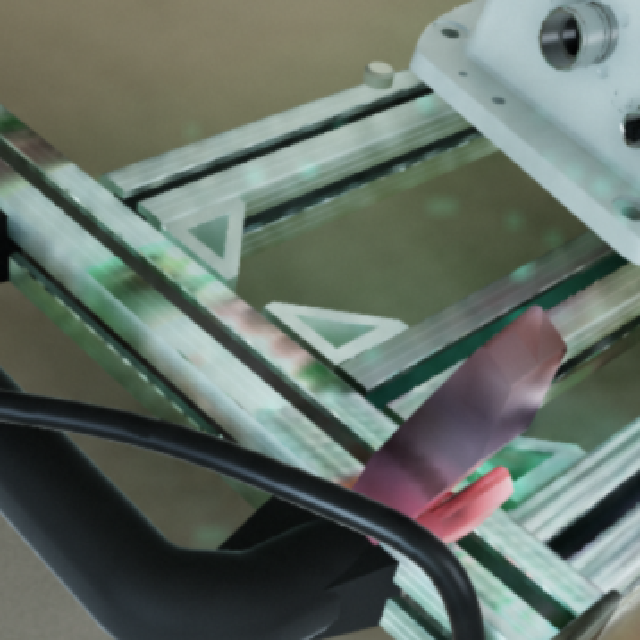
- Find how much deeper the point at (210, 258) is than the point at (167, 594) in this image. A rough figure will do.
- The point at (210, 258) sits 11 cm further back.
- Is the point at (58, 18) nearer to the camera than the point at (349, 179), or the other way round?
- The point at (349, 179) is the nearer one.
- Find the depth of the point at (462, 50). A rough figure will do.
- Estimated at 50 cm.
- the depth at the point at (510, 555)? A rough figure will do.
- Approximately 32 cm.
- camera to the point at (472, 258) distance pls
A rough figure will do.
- The camera is 50 cm from the point at (472, 258).
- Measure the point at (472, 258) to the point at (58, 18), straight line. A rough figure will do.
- The distance is about 26 cm.
